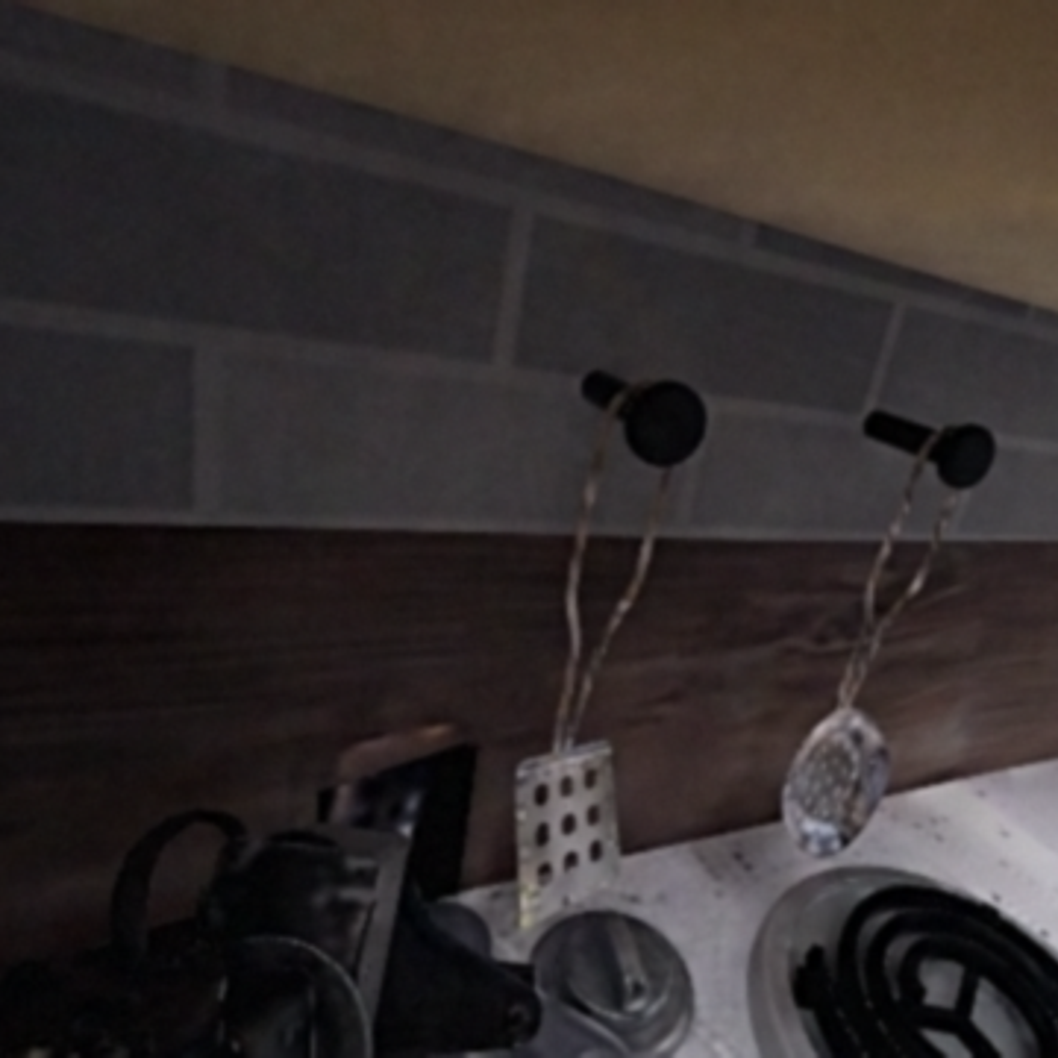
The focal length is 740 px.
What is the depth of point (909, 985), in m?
0.24
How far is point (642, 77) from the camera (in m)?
0.08
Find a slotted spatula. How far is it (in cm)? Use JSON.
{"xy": [580, 839], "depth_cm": 18.9}
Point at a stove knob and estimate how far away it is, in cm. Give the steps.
Position in the image: (589, 965)
Endpoints: (564, 941), (666, 1003)
Size in pixels = sqrt((666 - 564)^2 + (1003 - 941)^2) = 119 px
True size ≈ 3.6 cm
Distance from the camera = focal length * true size / size in pixels = 740 * 3.6 / 119 = 22.4 cm
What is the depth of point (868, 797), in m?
0.24
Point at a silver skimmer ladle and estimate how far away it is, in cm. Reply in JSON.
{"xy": [859, 809], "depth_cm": 24.2}
